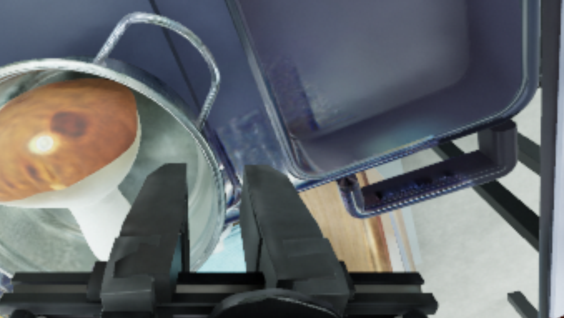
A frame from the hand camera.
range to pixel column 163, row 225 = 0.089 m.
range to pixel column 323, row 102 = 0.196 m.
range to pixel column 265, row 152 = 0.171 m.
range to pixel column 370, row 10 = 0.178 m.
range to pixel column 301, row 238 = 0.092 m.
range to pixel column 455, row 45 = 0.192 m.
